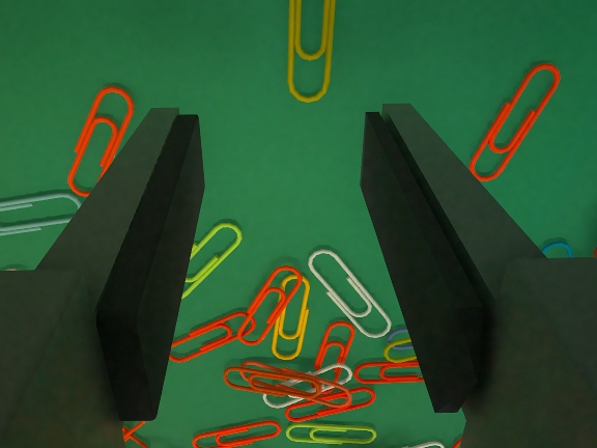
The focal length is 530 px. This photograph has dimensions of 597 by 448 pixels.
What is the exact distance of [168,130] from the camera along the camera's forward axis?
71mm

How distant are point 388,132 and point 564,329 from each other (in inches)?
1.73

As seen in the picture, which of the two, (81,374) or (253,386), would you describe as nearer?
(81,374)

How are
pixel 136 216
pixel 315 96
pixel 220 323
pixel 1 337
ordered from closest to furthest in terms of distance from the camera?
pixel 1 337 < pixel 136 216 < pixel 315 96 < pixel 220 323

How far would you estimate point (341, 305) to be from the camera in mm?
138

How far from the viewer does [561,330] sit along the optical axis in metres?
0.03

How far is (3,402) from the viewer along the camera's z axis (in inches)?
1.07

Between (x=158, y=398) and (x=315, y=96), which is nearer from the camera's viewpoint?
(x=158, y=398)

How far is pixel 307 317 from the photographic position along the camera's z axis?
14.0 centimetres

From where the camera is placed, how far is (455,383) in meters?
0.04

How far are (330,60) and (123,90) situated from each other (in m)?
0.04

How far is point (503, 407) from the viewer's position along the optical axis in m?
0.04

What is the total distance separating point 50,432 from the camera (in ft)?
0.10

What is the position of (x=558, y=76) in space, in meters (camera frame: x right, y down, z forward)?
(0.052, -0.030, 0.110)

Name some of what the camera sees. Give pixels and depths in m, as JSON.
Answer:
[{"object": "orange-red paper clip", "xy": [340, 357], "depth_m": 0.147}, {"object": "lime paper clip", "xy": [324, 426], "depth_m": 0.162}, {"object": "yellow paper clip", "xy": [294, 26], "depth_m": 0.103}]

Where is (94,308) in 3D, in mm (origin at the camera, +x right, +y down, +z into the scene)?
(-15, 6, 40)
